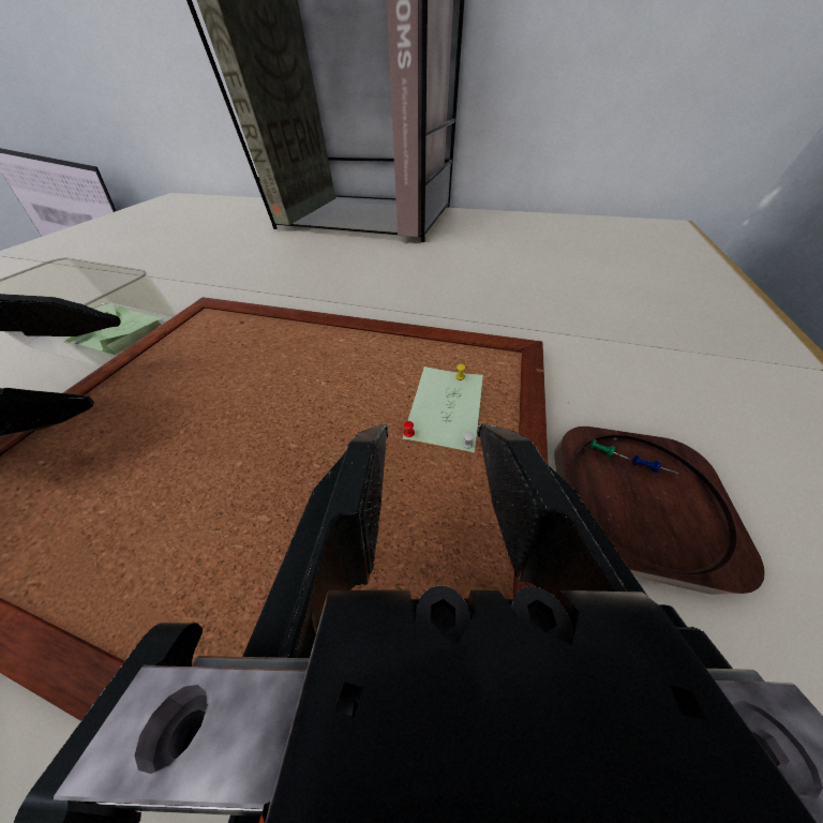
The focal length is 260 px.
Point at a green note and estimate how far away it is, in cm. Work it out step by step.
Position in the image: (459, 407)
Edge pixels: (413, 401), (478, 414)
Apparent size = √((478 - 413)² + (414 - 401)²) = 66 px
True size ≈ 5.1 cm
Distance from the camera = focal length × true size / apparent size = 260 × 5.1 / 66 = 20.1 cm
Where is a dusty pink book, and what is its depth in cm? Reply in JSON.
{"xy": [403, 66], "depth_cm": 30.4}
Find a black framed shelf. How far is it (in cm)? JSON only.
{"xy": [434, 185], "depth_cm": 43.1}
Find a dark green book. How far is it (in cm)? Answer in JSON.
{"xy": [277, 72], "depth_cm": 39.5}
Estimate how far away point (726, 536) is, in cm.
14.3
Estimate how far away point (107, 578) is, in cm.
13.9
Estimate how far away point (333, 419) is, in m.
0.199
